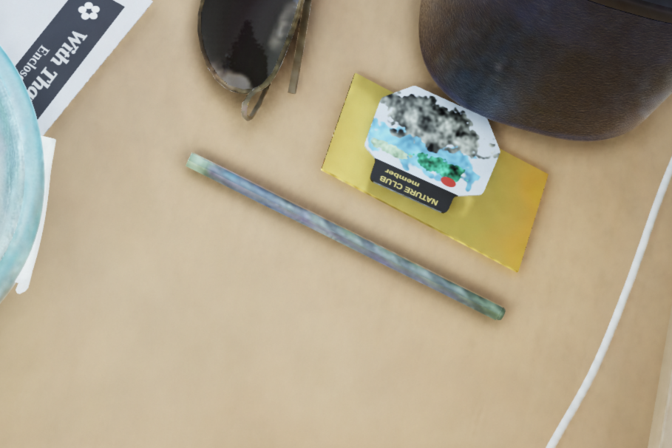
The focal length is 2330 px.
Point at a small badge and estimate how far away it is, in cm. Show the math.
Pixel: (439, 162)
Edge pixels: (371, 124), (490, 177)
Apparent size = sqrt((490 - 371)^2 + (177 - 124)^2) = 130 px
Actual size ≈ 5.8 cm
Distance from the camera = focal length * actual size / apparent size = 2330 * 5.8 / 130 = 104.0 cm
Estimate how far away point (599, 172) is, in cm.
106.5
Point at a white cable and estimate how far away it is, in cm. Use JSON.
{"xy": [658, 205], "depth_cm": 106.2}
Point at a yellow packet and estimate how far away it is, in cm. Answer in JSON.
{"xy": [499, 222], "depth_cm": 104.3}
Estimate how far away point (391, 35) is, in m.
1.064
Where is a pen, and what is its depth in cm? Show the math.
Pixel: (435, 284)
Edge pixels: (188, 158), (503, 315)
Apparent size = sqrt((503 - 188)^2 + (315 - 158)^2) = 352 px
Actual size ≈ 15.5 cm
Distance from the camera = focal length * actual size / apparent size = 2330 * 15.5 / 352 = 102.6 cm
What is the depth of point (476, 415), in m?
1.016
